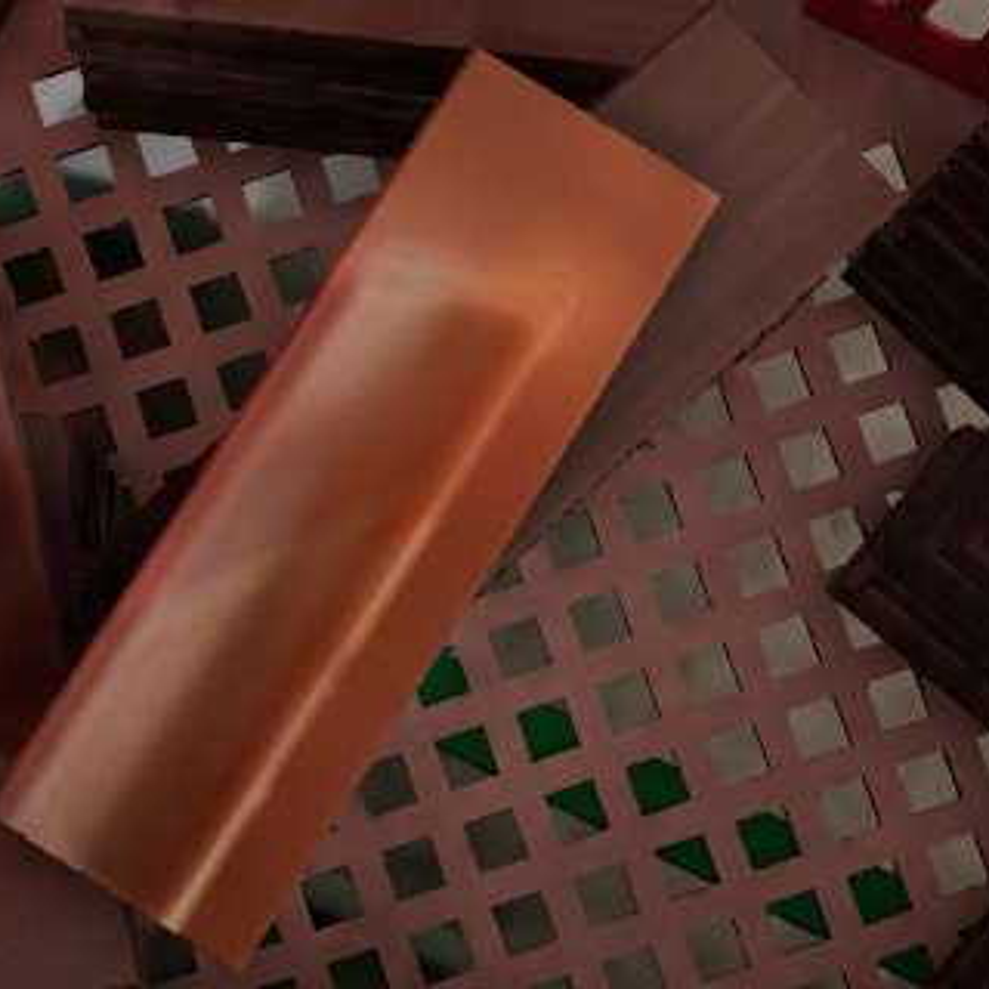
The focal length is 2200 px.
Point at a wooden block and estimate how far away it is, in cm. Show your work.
Location: (149, 768)
Edge pixels: (111, 892), (596, 117)
Apparent size = √((596 - 111)² + (892 - 117)²) = 914 px
Physical size ≈ 14.6 cm
Distance from the camera = focal length · physical size / apparent size = 2200 · 14.6 / 914 = 35.1 cm
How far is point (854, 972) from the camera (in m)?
0.500
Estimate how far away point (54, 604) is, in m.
0.372
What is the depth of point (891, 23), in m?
0.509
